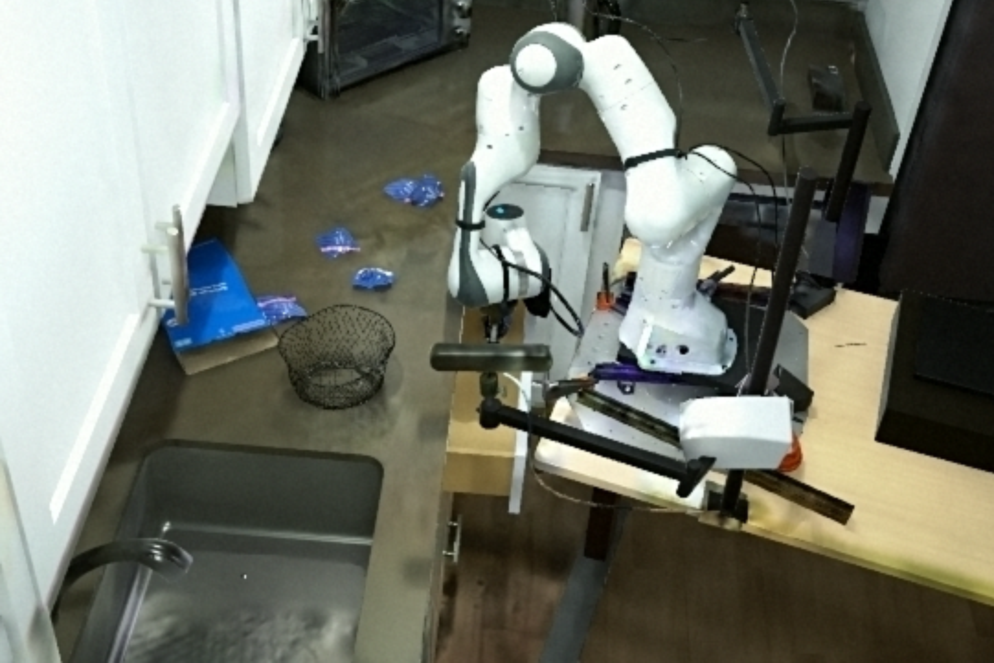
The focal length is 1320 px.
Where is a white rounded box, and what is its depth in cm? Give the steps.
Location: (717, 430)
Edges: (679, 420), (791, 420)
Apparent size = 791 − 679 = 112 px
Real size ≈ 16.8 cm
Depth = focal length × real size ÷ apparent size = 1320 × 16.8 ÷ 112 = 198.0 cm
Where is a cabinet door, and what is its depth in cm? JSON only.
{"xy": [269, 52], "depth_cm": 202.8}
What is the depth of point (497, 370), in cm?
190.7
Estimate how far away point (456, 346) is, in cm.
190.5
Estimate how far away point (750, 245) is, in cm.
314.1
